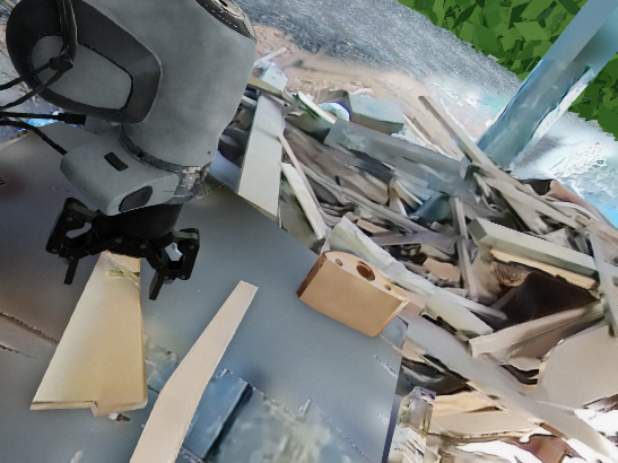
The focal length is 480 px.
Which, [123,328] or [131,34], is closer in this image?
[131,34]

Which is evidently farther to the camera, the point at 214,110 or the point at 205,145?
the point at 205,145

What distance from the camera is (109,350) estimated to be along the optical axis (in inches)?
19.60

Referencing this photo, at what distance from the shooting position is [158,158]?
0.400 meters

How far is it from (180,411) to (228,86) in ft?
1.073

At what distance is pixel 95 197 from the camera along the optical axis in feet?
1.238

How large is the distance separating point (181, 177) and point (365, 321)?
40.3 cm

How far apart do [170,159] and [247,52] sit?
111 mm

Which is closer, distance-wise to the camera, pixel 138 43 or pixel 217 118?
pixel 138 43

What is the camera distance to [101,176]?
0.382 meters

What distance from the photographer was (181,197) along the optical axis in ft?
1.435

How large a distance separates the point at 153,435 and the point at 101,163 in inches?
10.30

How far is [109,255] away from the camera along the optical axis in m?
0.589

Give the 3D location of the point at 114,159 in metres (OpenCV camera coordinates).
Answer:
(-0.163, -0.060, 0.395)

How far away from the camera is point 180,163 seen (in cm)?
40.7

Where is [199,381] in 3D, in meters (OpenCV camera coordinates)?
(-0.120, 0.164, 0.523)

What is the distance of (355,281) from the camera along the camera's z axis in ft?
2.232
